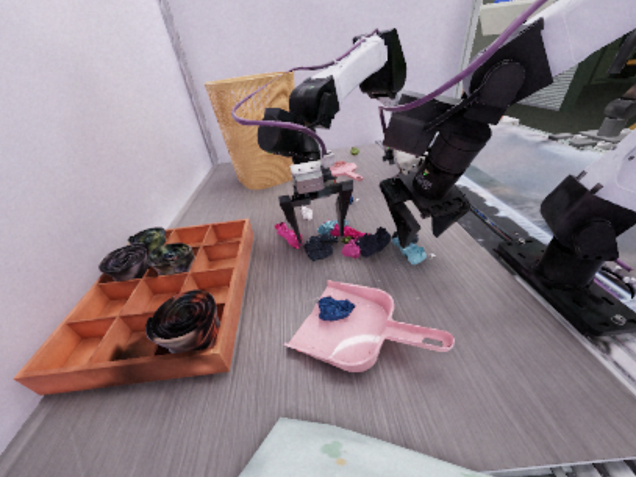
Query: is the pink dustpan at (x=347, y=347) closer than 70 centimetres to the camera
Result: yes
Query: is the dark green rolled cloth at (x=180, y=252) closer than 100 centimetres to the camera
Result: yes
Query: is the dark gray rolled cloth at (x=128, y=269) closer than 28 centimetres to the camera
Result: no
